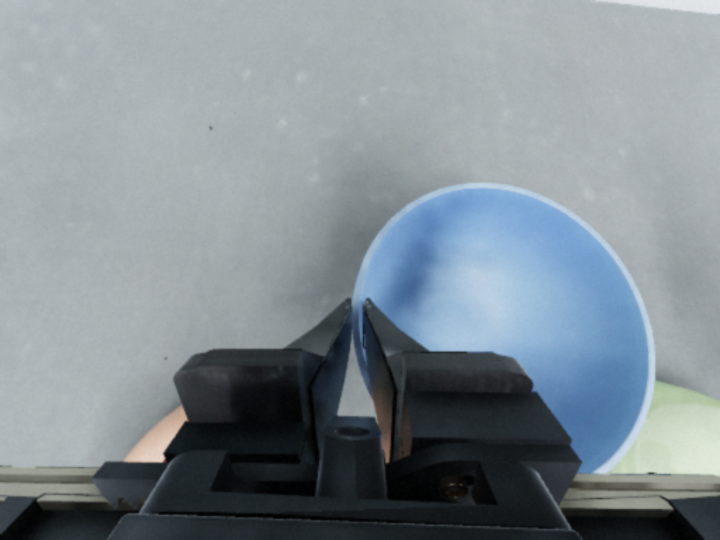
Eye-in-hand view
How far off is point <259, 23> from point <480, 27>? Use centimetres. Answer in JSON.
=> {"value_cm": 29.7}
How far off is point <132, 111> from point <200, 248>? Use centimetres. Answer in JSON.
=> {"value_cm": 18.1}
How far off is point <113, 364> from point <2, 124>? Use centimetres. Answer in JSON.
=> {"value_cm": 28.4}
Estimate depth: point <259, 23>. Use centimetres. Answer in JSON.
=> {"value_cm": 33.1}
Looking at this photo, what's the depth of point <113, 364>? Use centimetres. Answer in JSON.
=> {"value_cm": 22.1}
